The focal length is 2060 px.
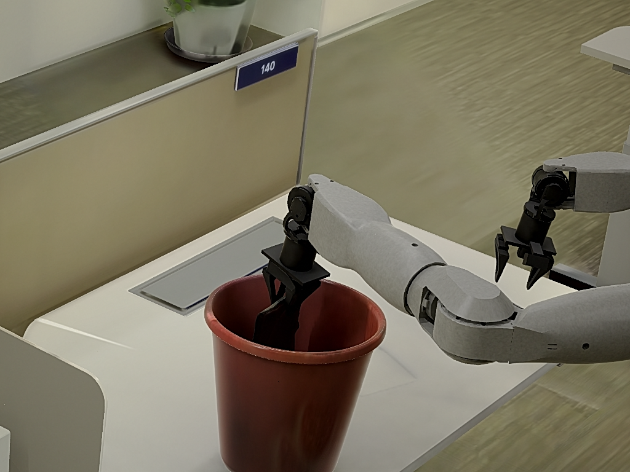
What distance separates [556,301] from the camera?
3025 mm

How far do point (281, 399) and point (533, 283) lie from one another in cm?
76.5

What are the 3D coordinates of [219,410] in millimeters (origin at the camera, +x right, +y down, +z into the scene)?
(-162, 296, 3484)

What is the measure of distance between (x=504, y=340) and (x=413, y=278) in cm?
19.1

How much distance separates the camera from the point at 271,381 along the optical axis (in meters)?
3.353

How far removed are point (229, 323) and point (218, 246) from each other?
2.538 ft

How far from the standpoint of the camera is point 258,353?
130.64 inches

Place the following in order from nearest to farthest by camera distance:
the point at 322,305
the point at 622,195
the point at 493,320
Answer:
the point at 493,320
the point at 322,305
the point at 622,195

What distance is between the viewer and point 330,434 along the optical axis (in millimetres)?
3446

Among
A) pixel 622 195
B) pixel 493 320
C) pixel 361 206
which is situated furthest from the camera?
pixel 622 195

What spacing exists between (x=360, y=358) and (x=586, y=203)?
686 mm

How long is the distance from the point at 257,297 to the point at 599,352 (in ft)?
2.466

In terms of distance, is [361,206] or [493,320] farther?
[361,206]

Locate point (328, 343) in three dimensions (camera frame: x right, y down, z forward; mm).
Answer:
(23, 187, 3590)

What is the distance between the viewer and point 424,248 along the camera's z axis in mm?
3130

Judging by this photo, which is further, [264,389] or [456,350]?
[264,389]

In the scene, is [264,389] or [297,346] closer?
[264,389]

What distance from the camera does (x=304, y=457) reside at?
3.445 m

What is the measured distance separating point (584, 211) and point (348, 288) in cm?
55.9

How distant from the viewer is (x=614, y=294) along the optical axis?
3045mm

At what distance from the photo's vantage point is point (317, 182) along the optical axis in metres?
3.311

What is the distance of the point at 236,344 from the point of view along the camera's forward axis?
3335 mm

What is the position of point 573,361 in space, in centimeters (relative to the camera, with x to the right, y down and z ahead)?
(38.0, 18.5, 303.2)
